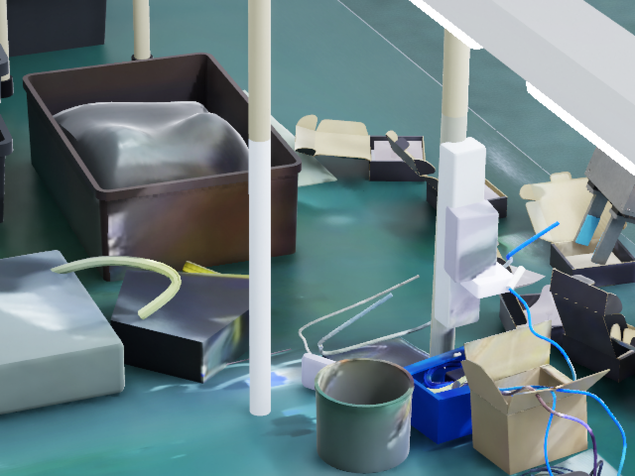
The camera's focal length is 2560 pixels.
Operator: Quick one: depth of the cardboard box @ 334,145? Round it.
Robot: 4.1 m
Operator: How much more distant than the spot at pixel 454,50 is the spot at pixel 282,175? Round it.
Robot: 0.5 m
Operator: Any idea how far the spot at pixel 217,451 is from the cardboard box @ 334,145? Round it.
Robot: 0.9 m
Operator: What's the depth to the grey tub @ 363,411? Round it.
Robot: 3.2 m
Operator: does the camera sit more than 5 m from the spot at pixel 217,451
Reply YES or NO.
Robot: NO
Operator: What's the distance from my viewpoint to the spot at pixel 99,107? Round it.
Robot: 4.1 m
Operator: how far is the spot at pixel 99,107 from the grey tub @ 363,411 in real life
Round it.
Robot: 1.0 m
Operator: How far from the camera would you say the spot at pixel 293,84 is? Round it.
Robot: 4.4 m
